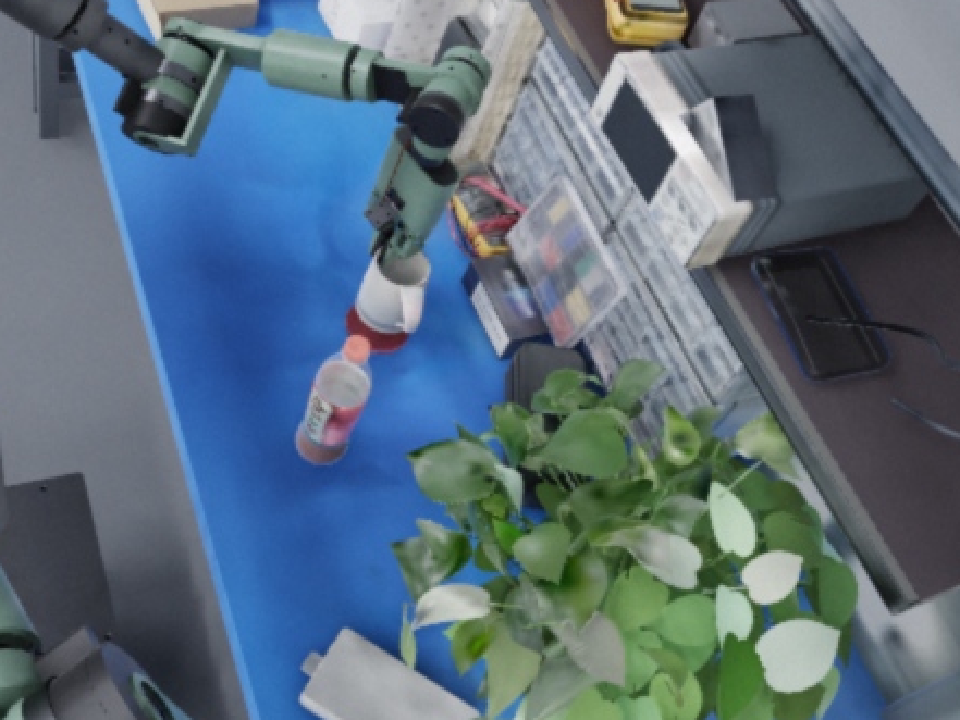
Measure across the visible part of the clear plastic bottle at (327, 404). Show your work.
True size: about 6.2 cm
Edge pixels: (309, 397), (359, 418)
Apparent size = sqrt((359 - 309)^2 + (418 - 397)^2) = 54 px
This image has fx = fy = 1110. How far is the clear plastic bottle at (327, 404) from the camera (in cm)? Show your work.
Distance from the camera = focal length * true size / apparent size = 1110 * 6.2 / 54 = 127.4 cm
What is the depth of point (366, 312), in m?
1.450
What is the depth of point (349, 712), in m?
1.178
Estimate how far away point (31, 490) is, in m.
1.670
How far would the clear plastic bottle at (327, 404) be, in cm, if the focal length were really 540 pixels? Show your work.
Distance from the camera = focal length * true size / apparent size = 540 * 6.2 / 54 = 62.0 cm
